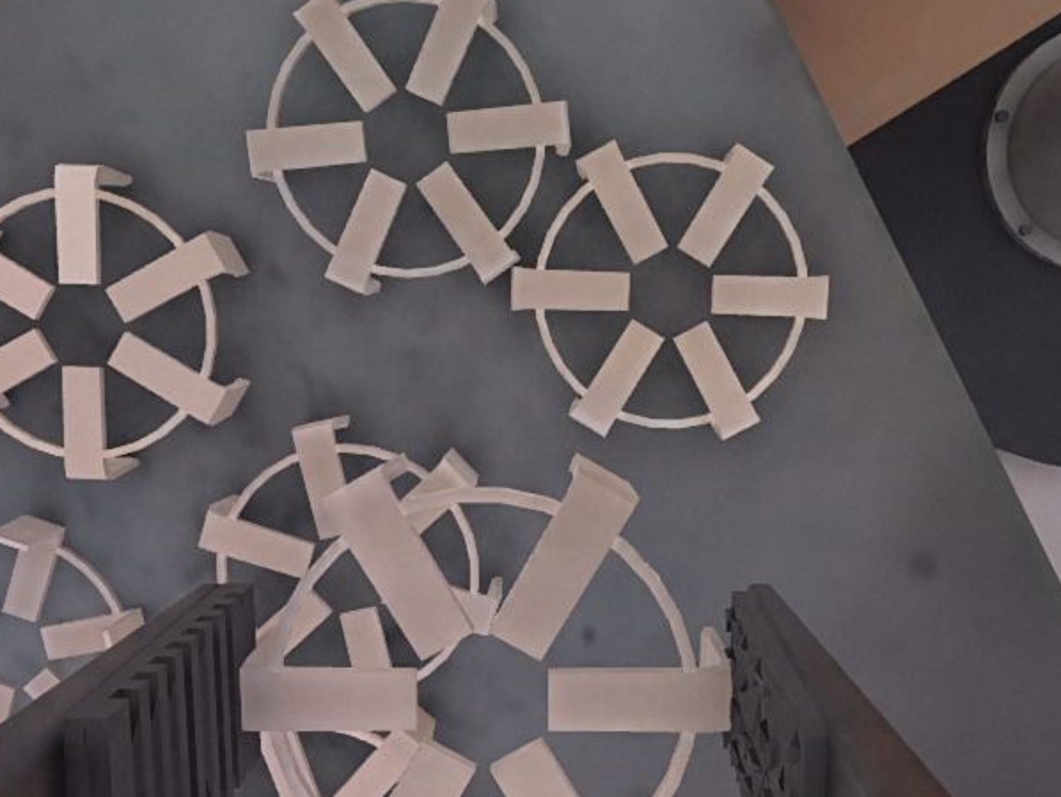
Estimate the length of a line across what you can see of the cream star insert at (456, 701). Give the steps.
Physical span ≈ 5.4 cm
Endpoints: (294, 796), (663, 583)
Apparent span = √((663 − 294)² + (796 − 583)²) = 426 px
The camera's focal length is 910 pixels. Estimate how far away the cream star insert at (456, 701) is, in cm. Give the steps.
Distance = focal length × physical span ÷ apparent span = 910 × 5.4 ÷ 426 = 11.5 cm
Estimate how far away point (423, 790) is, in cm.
11.6
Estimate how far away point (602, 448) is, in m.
0.20
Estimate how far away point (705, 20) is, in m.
0.19
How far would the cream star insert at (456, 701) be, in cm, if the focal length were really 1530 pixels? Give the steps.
Distance = focal length × physical span ÷ apparent span = 1530 × 5.4 ÷ 426 = 19.4 cm
